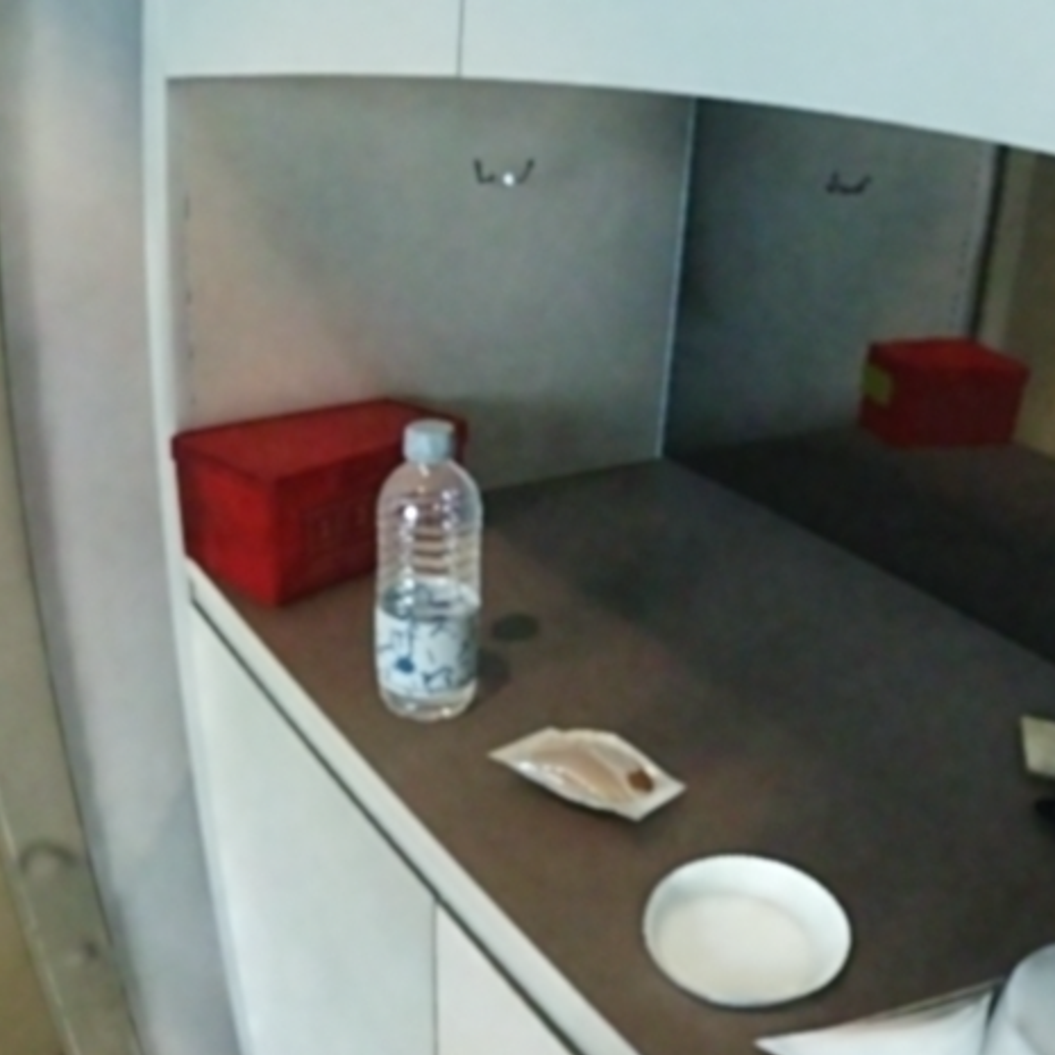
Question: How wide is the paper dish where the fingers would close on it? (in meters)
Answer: 0.105 m

